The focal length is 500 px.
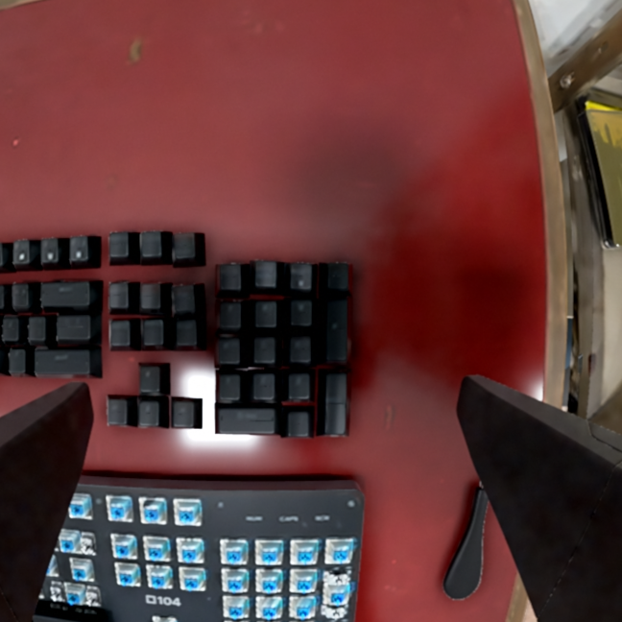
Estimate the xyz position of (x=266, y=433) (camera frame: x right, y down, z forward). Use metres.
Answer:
(-0.023, 0.064, 0.252)

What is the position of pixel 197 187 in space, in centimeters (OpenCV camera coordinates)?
(-6.1, -6.8, 26.2)

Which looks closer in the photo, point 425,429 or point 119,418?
point 119,418

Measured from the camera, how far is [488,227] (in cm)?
27.3

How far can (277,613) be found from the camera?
0.800 ft

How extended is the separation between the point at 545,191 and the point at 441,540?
218 mm

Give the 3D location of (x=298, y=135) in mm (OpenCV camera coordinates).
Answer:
(-5, -98, 266)

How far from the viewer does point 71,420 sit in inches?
3.54

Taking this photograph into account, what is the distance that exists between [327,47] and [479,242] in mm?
143

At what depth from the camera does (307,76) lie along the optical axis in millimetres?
267

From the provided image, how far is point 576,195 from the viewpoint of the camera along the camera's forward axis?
351mm

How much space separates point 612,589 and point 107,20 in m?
0.35

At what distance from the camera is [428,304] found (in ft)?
0.89

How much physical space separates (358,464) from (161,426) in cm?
11.0

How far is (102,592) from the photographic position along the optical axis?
24.1 cm

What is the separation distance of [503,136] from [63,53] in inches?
10.82

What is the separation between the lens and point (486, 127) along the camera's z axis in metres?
0.27

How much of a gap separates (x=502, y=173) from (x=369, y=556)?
237mm

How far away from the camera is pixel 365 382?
267mm

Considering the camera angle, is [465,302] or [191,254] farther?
[465,302]

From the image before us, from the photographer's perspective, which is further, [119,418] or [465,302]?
[465,302]
